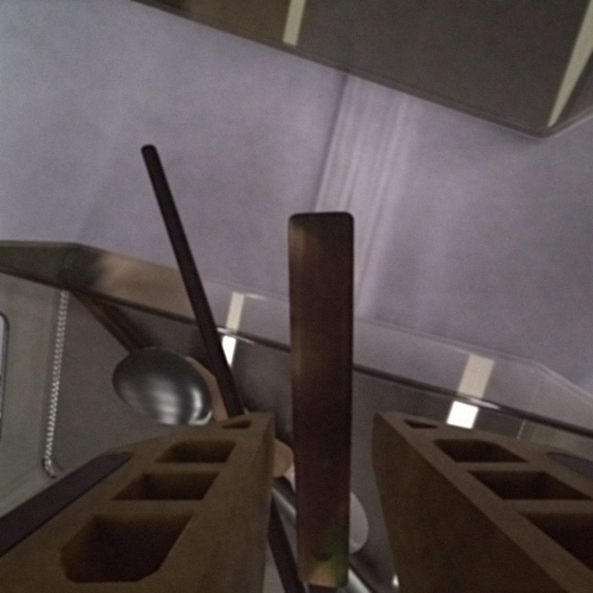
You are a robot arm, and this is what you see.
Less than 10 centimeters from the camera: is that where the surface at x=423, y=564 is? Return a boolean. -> True
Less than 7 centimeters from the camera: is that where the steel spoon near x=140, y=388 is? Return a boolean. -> False
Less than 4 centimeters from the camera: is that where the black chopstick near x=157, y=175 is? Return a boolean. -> False
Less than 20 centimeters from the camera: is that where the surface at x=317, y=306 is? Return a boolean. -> True
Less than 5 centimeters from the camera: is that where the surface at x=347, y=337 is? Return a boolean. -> False
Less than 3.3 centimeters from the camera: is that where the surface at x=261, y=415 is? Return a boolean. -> False
